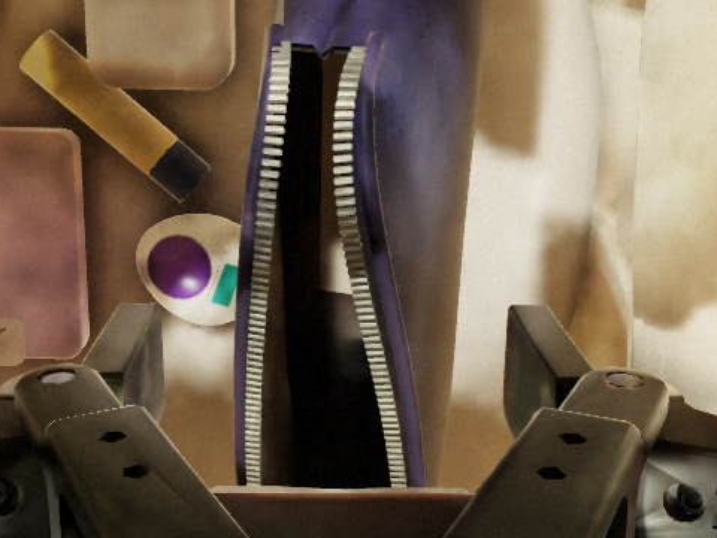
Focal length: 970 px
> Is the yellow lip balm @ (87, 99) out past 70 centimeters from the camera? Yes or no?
no
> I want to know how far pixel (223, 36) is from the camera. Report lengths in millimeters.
296 millimeters
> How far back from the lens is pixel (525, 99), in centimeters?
32.6 centimeters
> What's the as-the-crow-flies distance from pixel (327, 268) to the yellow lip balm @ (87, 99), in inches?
3.7 inches
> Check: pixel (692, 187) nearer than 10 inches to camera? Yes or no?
yes
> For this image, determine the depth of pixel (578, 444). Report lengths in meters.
0.104 meters
